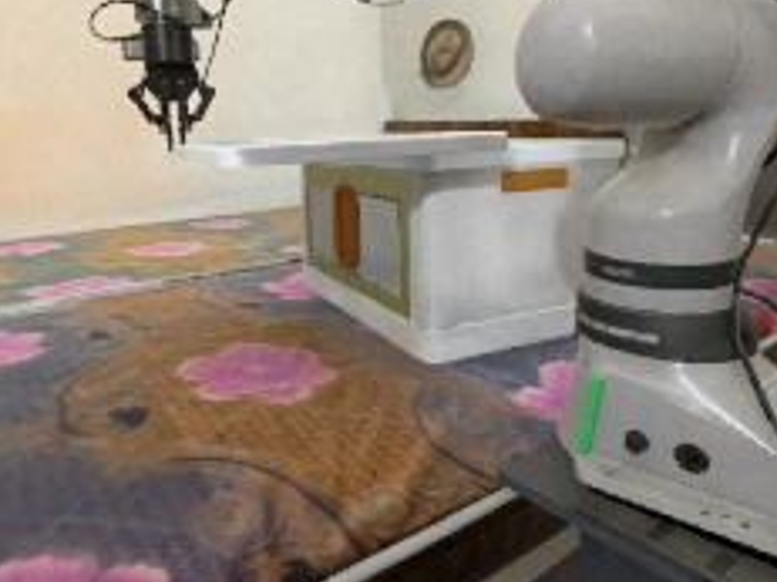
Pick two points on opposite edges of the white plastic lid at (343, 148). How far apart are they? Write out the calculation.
True span ≈ 48.5 cm
Edge pixels: (165, 157), (507, 140)
Span in pixels = √((507 − 165)² + (157 − 140)²) = 342 px
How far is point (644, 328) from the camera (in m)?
0.434
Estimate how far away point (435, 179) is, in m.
0.733
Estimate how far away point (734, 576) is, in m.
0.378
